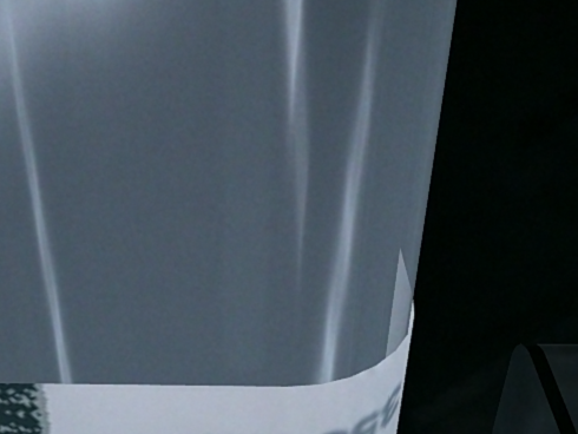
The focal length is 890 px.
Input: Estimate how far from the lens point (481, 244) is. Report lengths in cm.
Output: Approx. 13.6 cm.
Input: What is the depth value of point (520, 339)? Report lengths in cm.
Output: Approx. 14.6 cm.
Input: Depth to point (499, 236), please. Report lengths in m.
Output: Approx. 0.135 m.
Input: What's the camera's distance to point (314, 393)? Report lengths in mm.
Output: Approx. 79 mm.
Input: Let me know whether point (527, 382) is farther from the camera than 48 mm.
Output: Yes.
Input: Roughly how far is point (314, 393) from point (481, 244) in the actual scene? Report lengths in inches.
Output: Approx. 2.5 in.
